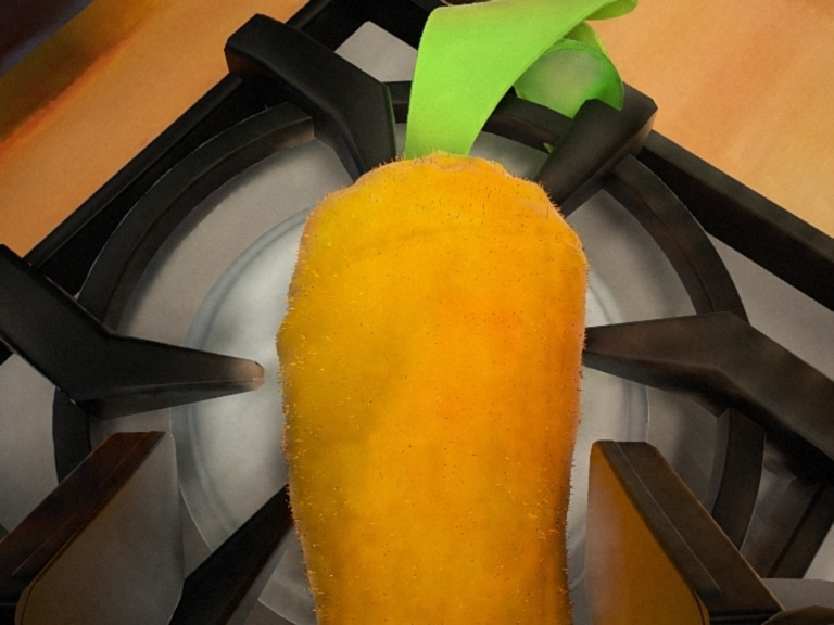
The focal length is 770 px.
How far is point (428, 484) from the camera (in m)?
0.082
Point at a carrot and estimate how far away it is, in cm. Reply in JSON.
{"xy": [403, 518], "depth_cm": 8.2}
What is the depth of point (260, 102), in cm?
15.3
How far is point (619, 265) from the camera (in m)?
0.150
